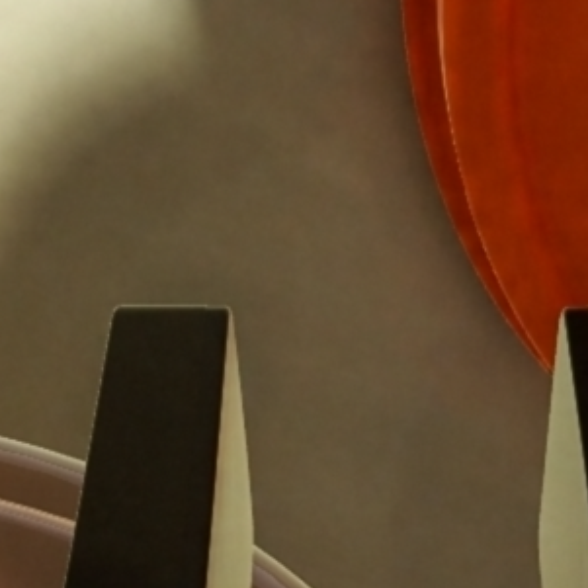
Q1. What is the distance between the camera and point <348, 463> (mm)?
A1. 161 mm

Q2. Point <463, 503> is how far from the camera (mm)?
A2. 164 mm

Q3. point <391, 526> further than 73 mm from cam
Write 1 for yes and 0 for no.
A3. 1

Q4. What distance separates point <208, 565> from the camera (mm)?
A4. 70 mm

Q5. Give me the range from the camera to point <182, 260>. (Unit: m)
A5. 0.144 m

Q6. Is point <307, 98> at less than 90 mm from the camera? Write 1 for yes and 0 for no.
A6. 0

